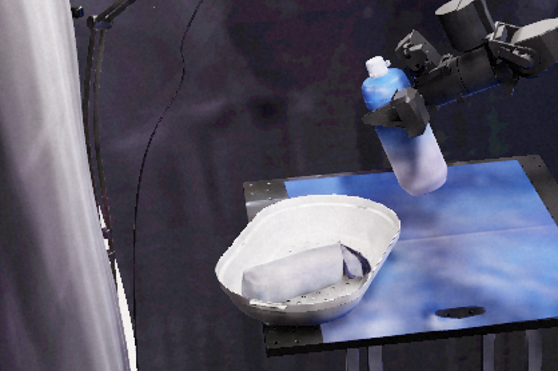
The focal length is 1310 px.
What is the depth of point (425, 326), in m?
1.745
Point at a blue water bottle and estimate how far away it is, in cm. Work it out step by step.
Position in the image: (417, 152)
Edge pixels: (391, 164), (437, 143)
Size in the image = √((437 − 391)² + (164 − 143)²) = 51 px
Real size ≈ 7.4 cm
Depth = focal length × real size ÷ size in the image = 1310 × 7.4 ÷ 51 = 190.1 cm
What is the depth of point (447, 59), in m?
1.853
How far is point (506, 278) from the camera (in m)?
1.846
